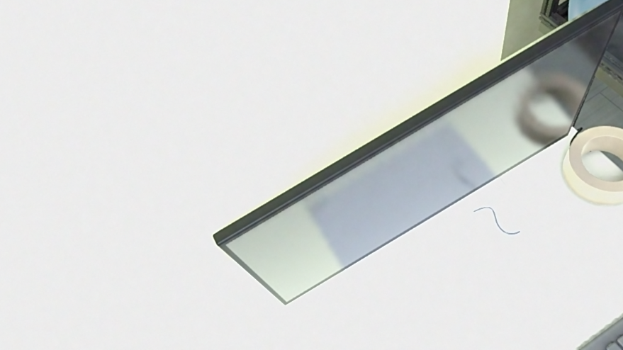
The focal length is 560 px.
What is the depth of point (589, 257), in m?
0.84
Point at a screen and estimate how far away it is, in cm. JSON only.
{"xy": [493, 128], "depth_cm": 70.1}
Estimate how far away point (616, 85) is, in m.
0.97
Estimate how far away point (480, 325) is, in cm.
83.2
